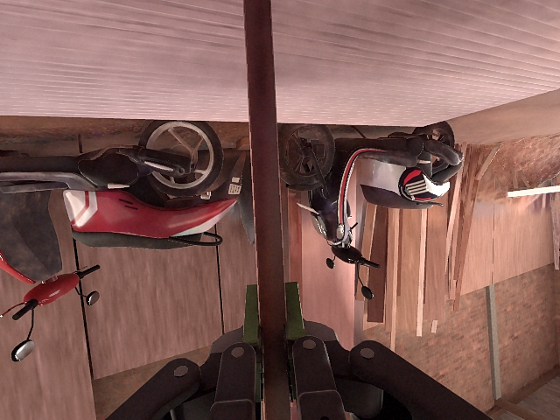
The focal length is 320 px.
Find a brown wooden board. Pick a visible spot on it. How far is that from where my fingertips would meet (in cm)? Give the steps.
Where the fingertips would meet: pixel (272, 303), depth ≈ 15.6 cm
Brown wooden board: pixel (263, 79), depth ≈ 12.3 cm
Ahead = object depth − fingertip depth = 12.3 − 15.6 = -3.3 cm
Right of the fingertips ≈ -0.3 cm
Down from the fingertips ≈ -9.7 cm
Distance = √(ahead² + right² + down²) = √((-3.3)² + (-0.3)² + (-9.7)²) = 10.3 cm
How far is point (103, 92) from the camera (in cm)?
55.8
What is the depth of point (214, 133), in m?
1.81
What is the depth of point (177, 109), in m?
0.70
